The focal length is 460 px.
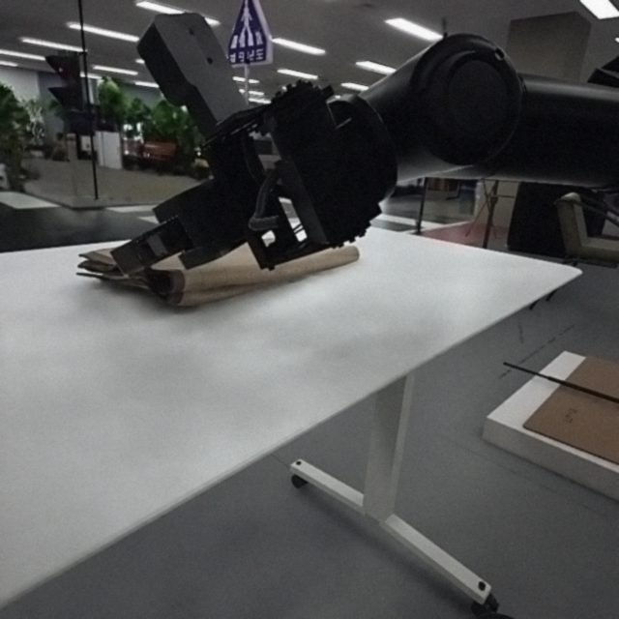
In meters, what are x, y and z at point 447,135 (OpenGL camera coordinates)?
(0.082, 0.103, -0.273)

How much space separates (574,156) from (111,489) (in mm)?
370

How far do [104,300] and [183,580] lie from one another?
847 mm

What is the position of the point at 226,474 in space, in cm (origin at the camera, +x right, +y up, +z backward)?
(-4.7, -9.3, -25.9)

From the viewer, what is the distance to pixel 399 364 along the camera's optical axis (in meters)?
0.406

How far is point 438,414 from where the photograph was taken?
1795 mm

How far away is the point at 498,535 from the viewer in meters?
1.238

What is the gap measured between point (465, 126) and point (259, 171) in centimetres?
13.6

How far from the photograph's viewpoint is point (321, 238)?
29.8 centimetres

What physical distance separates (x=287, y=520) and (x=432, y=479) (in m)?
0.487

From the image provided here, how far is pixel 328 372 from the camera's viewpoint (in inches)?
15.01

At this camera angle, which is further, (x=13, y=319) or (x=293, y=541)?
(x=293, y=541)

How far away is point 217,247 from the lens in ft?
1.117

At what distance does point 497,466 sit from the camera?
1.512 meters

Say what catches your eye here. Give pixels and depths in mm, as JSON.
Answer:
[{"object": "black rod", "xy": [580, 389], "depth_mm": 1775}, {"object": "white box", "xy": [509, 426], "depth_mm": 1571}]

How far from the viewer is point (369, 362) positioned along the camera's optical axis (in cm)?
40.5

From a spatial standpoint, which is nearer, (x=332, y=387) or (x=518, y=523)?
(x=332, y=387)

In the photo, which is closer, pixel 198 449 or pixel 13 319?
pixel 198 449
